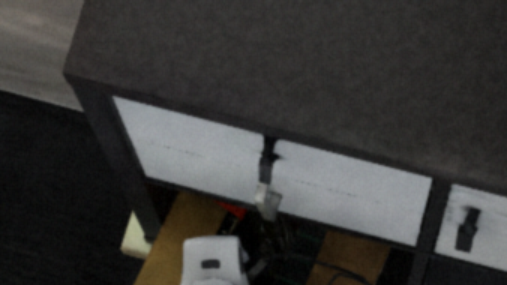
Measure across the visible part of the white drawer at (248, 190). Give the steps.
Physical span ≈ 32.7 cm
Edges: (141, 163), (418, 235)
Span in pixels = √((418 − 141)² + (235 − 163)²) = 286 px
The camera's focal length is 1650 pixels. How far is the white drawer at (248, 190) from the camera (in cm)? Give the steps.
Depth = focal length × physical span / span in pixels = 1650 × 32.7 / 286 = 188.7 cm
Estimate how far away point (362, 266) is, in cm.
204.3
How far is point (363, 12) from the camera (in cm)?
159.2
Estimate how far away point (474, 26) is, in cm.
158.2
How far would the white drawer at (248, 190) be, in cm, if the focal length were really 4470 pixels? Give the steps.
Depth = focal length × physical span / span in pixels = 4470 × 32.7 / 286 = 511.1 cm
